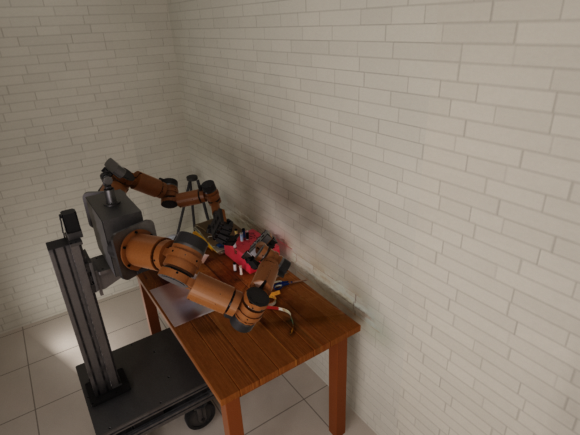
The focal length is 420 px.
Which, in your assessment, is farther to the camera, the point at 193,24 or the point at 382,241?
the point at 193,24

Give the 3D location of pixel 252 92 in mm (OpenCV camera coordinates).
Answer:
(-212, -713, 2396)

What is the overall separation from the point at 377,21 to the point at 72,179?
252.8cm

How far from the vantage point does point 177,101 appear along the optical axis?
3.345 m

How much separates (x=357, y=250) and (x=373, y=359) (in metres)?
0.585

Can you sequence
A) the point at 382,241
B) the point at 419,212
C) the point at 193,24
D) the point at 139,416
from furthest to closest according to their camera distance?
the point at 193,24 → the point at 139,416 → the point at 382,241 → the point at 419,212

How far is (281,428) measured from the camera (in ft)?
7.702

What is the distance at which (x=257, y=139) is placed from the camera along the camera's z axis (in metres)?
2.502

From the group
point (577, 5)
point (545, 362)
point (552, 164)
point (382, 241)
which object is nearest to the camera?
point (577, 5)

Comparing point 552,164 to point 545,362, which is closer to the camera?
point 552,164

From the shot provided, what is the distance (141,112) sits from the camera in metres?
3.222

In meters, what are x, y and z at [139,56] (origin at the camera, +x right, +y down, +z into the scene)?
(-1.104, -1.183, 3.081)

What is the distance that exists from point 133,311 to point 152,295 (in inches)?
50.45

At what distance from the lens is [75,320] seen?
74.21 inches

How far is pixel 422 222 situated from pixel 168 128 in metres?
2.432

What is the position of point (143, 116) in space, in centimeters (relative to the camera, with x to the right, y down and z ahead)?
(-113.4, -77.6, 323.8)

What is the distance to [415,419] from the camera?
1970 millimetres

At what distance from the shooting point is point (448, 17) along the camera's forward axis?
1.290 meters

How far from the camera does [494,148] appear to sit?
4.205 ft

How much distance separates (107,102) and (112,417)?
7.035 ft

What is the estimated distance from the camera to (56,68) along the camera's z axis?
2.818 meters

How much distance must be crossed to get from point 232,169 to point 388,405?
1753 millimetres

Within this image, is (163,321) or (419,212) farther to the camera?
(163,321)
